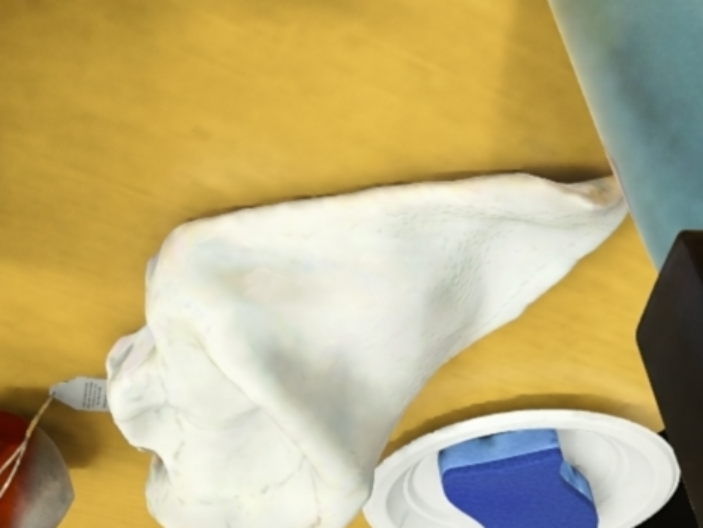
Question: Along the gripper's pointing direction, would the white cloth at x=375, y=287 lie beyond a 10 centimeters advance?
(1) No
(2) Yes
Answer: (2) Yes

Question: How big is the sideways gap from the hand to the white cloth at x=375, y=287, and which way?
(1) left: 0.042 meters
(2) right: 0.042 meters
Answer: (2) right: 0.042 meters

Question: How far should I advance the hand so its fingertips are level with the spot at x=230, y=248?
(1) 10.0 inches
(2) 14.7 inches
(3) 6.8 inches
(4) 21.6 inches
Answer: (3) 6.8 inches

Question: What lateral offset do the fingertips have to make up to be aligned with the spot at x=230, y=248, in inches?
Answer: Left: 0.6 inches

